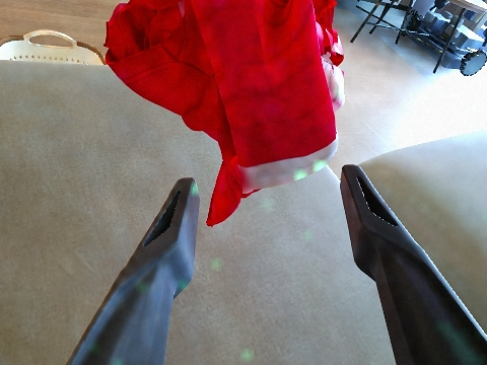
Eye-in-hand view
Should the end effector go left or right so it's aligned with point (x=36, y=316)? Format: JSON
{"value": "left"}
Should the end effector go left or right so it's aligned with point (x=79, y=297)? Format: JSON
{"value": "left"}
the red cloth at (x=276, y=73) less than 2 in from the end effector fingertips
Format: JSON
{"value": true}
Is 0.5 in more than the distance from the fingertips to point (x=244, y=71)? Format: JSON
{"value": false}
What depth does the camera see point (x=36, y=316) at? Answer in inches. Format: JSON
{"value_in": 10.7}
